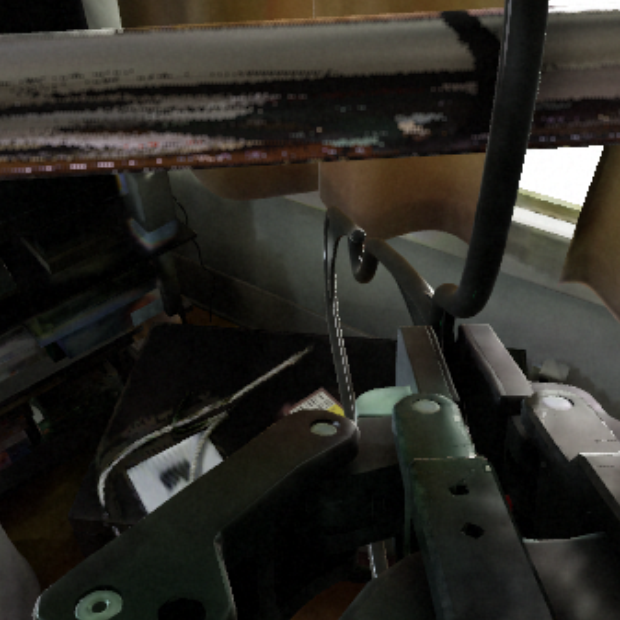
Give the 3D distance separating the point at (166, 493) and the white paper card @ (166, 479).
Answer: 0.03 m
Checking: how far is the white paper card @ (166, 479) from my camera right now?
Answer: 1.46 m
Figure out whether the point at (604, 394) or the point at (597, 118) is nearer the camera.
Answer: the point at (597, 118)
Tell me the distance from the viewpoint to the point at (260, 459).
Answer: 0.11 m
Kindly provide the distance between the point at (597, 118) and the point at (604, 394).
Answer: 1.81 m
Check whether the distance from the camera to the point at (166, 493) is below 1 m. Reply YES or NO.
Answer: NO
What depth would a depth sensor at the camera report for the point at (218, 359)?
Answer: 1.70 m
